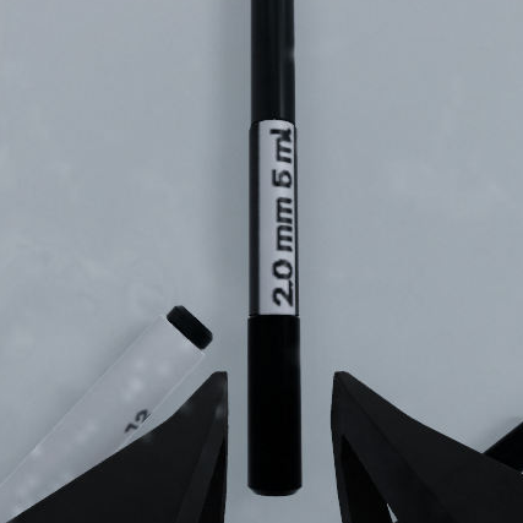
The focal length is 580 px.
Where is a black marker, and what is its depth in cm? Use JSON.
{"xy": [276, 136], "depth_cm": 14.4}
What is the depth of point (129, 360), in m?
0.14
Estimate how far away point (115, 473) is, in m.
0.07
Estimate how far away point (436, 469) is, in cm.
7.3
